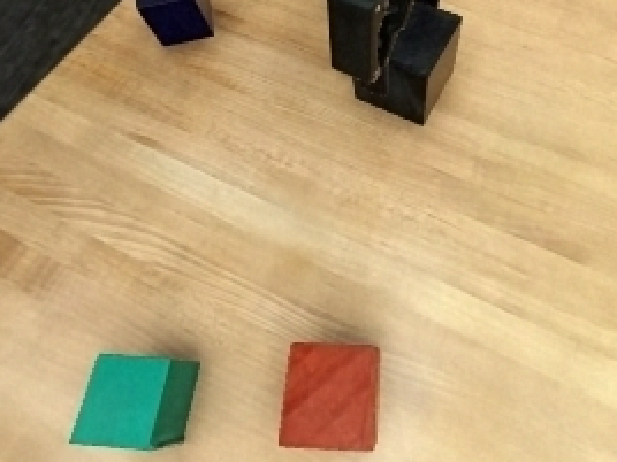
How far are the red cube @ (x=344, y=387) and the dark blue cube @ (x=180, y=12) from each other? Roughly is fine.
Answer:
approximately 33 centimetres
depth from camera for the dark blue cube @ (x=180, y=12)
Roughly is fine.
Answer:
approximately 39 centimetres
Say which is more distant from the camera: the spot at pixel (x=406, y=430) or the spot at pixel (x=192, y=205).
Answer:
the spot at pixel (x=192, y=205)
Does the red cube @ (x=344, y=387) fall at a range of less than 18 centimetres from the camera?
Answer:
nope
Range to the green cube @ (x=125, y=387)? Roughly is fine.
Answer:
approximately 29 centimetres
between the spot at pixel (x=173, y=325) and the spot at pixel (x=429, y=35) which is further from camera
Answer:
the spot at pixel (x=173, y=325)
